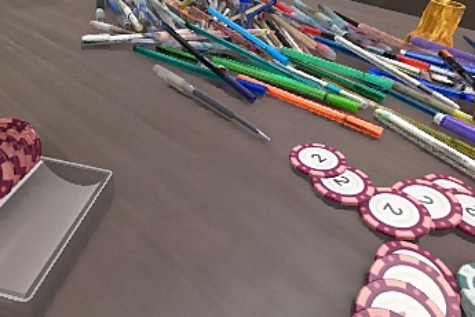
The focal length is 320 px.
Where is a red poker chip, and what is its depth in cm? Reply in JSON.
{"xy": [431, 192], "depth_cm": 20.8}
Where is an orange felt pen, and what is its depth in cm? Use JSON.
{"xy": [343, 119], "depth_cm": 27.8}
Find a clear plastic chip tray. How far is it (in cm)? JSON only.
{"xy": [6, 236], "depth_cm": 15.8}
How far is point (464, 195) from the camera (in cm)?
21.2
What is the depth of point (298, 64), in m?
0.36
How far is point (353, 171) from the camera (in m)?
0.22
